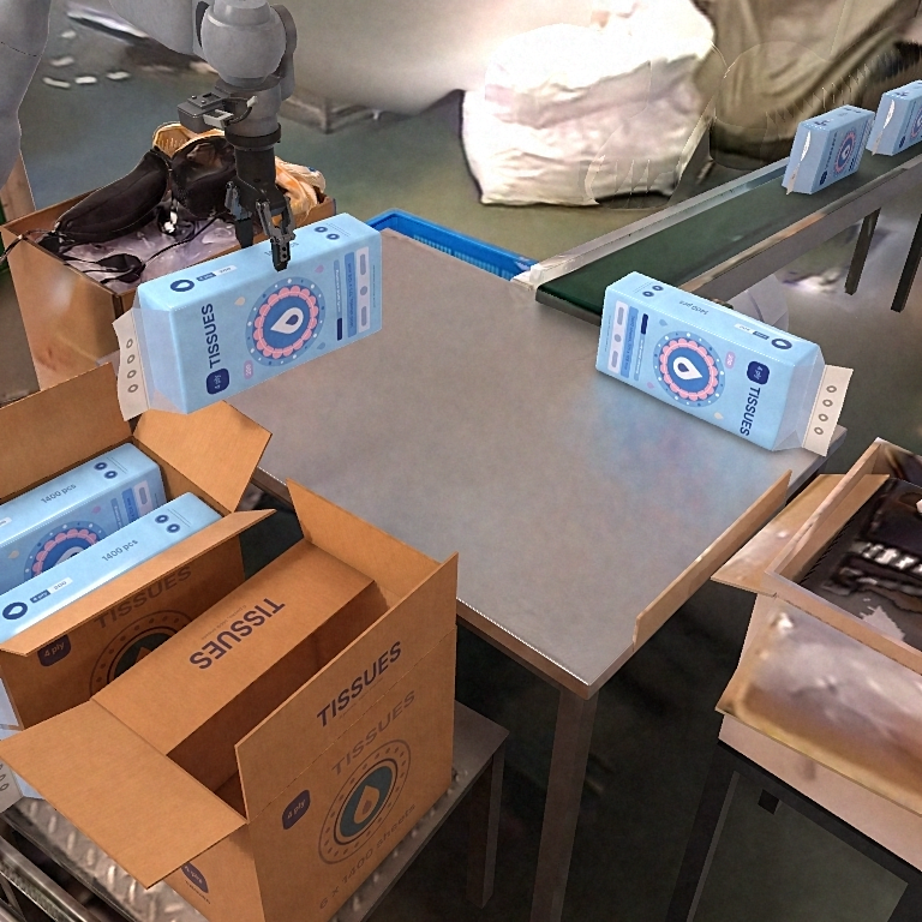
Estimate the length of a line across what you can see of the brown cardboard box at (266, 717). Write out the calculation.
Real span: about 47.0 cm
Edges: (126, 872), (417, 551)
Apparent span = sqrt((417 - 126)^2 + (872 - 551)^2) = 433 px
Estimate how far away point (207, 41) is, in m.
1.180
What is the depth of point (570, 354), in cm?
182.5
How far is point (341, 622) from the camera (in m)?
1.471
